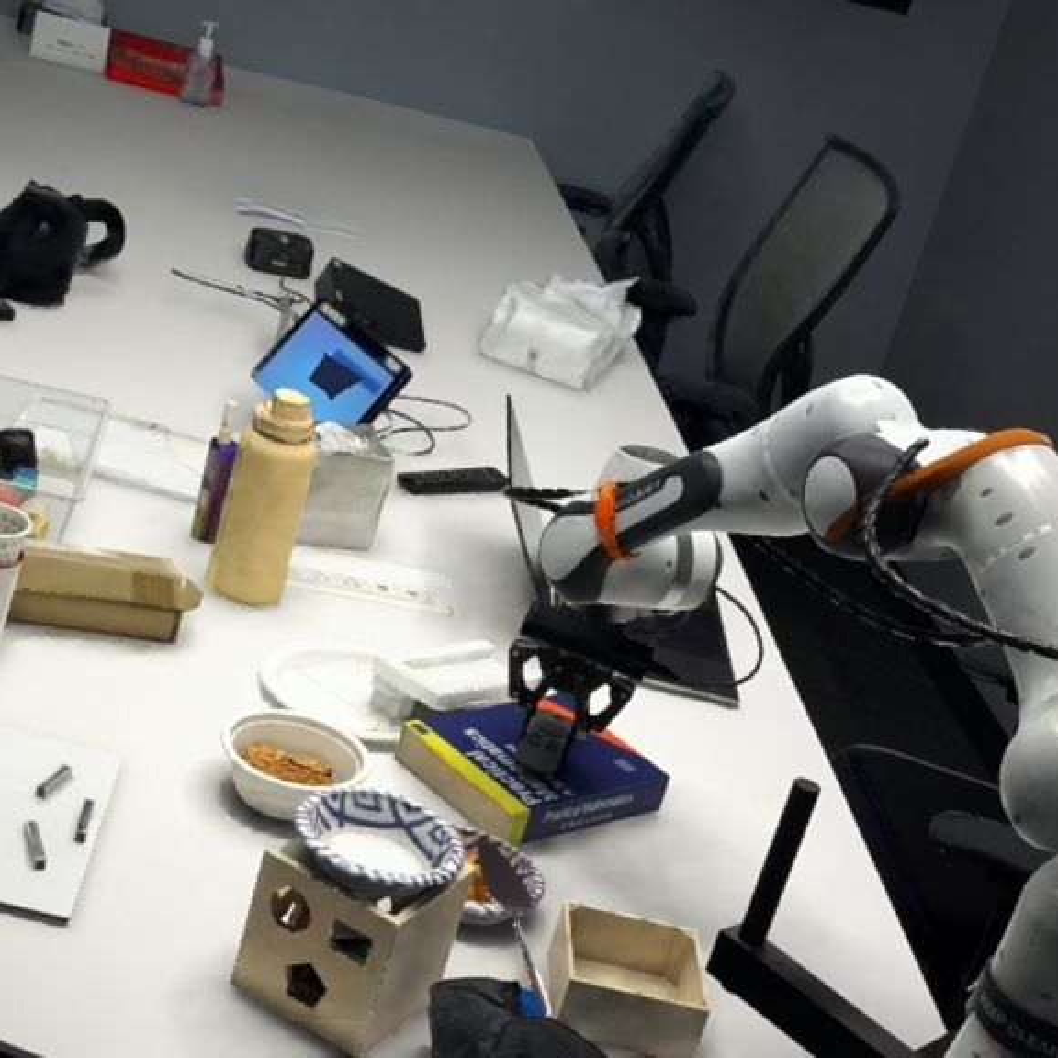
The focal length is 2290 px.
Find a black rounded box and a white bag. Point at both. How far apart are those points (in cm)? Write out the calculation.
Black rounded box: pixel (276, 258), depth ≈ 388.0 cm
White bag: pixel (592, 326), depth ≈ 376.7 cm
Offset across the image ≈ 54.1 cm
Depth offset = 388.0 − 376.7 = 11.3 cm
Total distance = √(offset across the image² + depth offset²) = √(54.1² + 11.3²) = 55.3 cm
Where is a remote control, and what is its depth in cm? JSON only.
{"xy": [544, 759], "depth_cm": 240.6}
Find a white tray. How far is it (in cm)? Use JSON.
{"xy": [463, 675], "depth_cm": 261.4}
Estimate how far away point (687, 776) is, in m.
2.593
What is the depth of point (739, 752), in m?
2.680
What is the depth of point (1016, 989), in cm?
174.4
